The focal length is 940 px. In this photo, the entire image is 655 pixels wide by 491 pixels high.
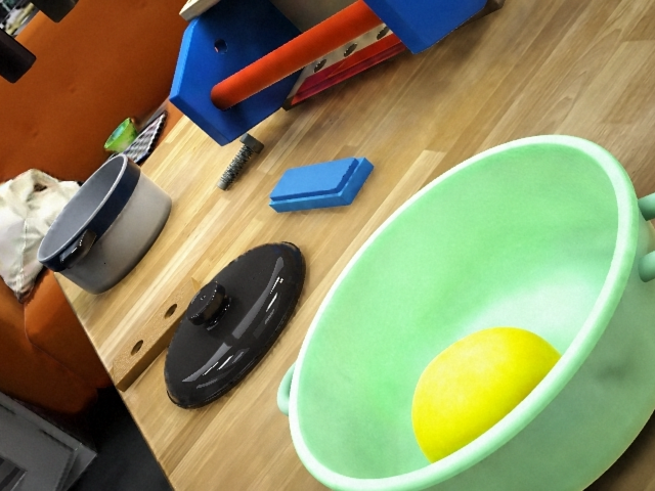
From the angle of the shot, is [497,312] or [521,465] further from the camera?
[497,312]

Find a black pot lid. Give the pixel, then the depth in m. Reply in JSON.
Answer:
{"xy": [252, 300], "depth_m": 0.561}

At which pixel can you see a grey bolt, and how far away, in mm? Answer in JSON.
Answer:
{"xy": [255, 144], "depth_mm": 772}

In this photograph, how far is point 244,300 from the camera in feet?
1.866

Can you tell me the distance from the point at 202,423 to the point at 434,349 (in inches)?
7.36

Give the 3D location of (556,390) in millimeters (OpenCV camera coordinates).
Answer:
(66, 42, 270)

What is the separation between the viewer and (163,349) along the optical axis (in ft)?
2.161

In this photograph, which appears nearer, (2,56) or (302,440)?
(302,440)

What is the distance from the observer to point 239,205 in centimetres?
73.6

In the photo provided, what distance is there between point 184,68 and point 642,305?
1.677ft

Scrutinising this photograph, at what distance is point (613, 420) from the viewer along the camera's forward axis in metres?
0.287

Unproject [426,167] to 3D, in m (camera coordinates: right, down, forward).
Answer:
(0.057, -0.045, 0.543)

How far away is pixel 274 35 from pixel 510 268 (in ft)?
1.445

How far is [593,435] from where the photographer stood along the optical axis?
286 millimetres

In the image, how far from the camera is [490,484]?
0.287 metres

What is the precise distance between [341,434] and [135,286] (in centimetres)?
46.1

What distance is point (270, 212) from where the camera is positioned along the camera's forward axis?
26.69 inches

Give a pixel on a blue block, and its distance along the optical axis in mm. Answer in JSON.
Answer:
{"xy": [342, 185], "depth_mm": 586}

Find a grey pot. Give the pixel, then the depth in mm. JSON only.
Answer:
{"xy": [86, 243], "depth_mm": 795}

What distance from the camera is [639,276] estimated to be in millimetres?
288

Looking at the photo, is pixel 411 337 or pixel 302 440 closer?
pixel 302 440
